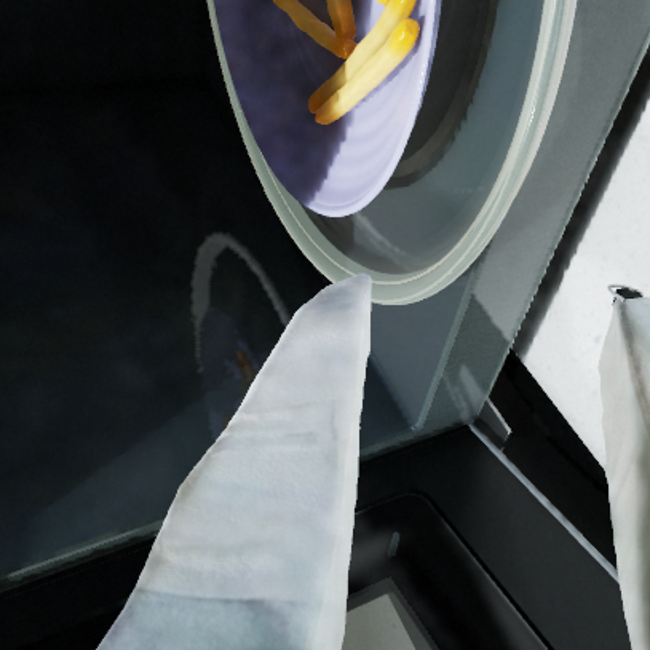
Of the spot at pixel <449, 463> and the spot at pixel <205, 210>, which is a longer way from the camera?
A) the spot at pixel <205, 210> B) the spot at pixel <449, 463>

A

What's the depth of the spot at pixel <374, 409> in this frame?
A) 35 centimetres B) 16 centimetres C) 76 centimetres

A

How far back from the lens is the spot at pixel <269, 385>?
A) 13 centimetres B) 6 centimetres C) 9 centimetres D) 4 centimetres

C

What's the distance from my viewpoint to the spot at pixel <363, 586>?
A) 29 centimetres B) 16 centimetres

A

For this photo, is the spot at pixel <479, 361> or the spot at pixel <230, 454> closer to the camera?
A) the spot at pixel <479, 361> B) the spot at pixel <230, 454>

B

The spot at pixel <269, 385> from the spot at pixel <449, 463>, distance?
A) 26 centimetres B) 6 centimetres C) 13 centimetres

A

